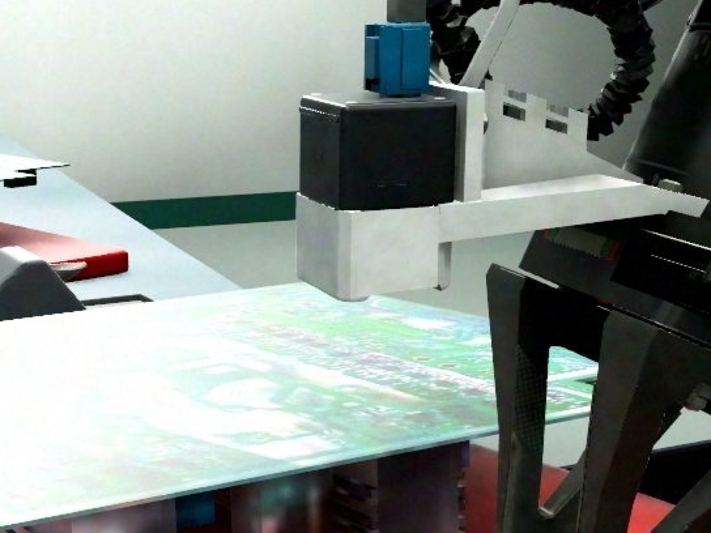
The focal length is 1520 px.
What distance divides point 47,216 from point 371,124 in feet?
4.511

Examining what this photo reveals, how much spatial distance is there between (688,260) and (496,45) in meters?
0.067

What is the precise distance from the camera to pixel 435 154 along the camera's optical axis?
356 mm

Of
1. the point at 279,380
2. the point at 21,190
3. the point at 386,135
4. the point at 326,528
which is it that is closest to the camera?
the point at 386,135

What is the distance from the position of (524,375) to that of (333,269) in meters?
0.082

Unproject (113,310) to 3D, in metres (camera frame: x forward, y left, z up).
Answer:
(0.852, 0.137, -0.024)

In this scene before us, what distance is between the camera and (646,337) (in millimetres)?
357

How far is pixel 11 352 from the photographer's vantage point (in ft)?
2.422

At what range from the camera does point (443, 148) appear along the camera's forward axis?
0.357 m

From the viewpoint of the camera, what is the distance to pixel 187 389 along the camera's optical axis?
2.110 feet

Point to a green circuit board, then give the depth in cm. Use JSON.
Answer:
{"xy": [88, 489], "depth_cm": 49.7}

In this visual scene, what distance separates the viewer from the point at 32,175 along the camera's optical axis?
1.318 metres

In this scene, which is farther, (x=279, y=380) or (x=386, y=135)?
(x=279, y=380)

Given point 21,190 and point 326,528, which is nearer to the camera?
point 326,528

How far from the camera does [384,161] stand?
0.352 meters

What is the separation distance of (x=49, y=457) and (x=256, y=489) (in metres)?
0.083

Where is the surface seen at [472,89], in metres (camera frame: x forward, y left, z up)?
(0.357, -0.026, 0.040)

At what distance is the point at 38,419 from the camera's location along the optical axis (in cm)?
59.6
